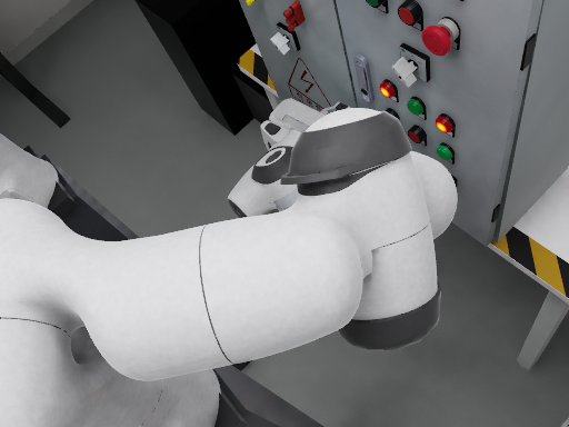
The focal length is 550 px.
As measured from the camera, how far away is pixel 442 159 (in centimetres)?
99.1

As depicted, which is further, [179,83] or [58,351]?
[179,83]

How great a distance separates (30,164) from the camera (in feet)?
3.059

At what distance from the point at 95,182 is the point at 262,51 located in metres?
1.513

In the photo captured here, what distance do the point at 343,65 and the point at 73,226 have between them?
0.583 meters

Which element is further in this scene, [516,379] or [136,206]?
[136,206]

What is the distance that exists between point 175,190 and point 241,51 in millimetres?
659

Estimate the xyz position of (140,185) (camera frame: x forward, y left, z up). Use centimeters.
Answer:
(245.9, 64.4, 12.7)

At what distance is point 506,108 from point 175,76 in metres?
2.223

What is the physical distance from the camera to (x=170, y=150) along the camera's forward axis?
2508 millimetres

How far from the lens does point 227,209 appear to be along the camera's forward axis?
2.281 meters

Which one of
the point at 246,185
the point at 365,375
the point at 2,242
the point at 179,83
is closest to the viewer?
the point at 2,242

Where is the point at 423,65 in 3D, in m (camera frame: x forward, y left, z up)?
(0.799, -0.203, 0.215)

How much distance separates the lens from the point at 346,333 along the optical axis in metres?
0.489

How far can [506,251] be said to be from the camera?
3.672ft

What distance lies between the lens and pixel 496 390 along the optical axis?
1713mm

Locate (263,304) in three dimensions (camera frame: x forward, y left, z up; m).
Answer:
(0.375, 0.014, -0.062)

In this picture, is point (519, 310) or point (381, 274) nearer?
point (381, 274)

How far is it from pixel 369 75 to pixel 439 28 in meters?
0.284

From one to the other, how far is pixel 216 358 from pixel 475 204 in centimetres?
75.7

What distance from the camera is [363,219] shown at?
1.427 ft

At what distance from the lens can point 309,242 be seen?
38.4 cm

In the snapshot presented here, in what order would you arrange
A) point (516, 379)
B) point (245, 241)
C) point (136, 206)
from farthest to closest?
1. point (136, 206)
2. point (516, 379)
3. point (245, 241)
